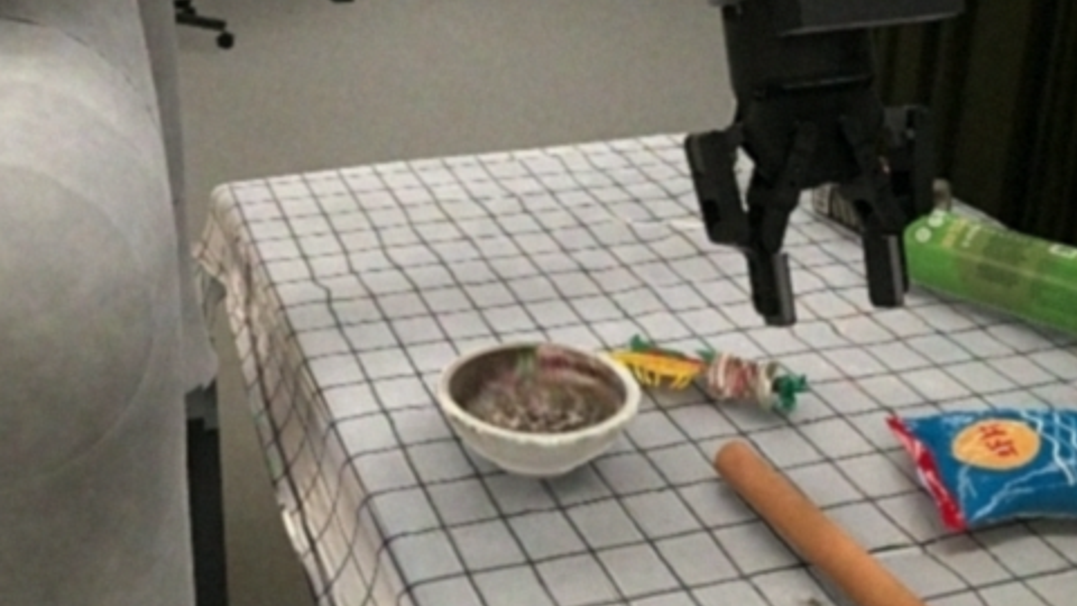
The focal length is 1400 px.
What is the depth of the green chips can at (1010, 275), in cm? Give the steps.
True size ~ 6.2 cm
Opposite edges: (1000, 309), (1023, 236)
Size in pixels = sqrt((1023 - 1000)**2 + (309 - 236)**2) = 77 px
Distance = focal length * true size / size in pixels = 1400 * 6.2 / 77 = 112.7 cm
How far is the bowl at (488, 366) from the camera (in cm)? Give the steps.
True size ~ 12.5 cm
Opposite edges: (442, 409), (638, 409)
Size in pixels = 638 - 442 = 196 px
Distance = focal length * true size / size in pixels = 1400 * 12.5 / 196 = 89.3 cm
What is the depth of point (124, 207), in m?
0.36
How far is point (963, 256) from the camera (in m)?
1.14
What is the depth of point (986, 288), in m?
1.13
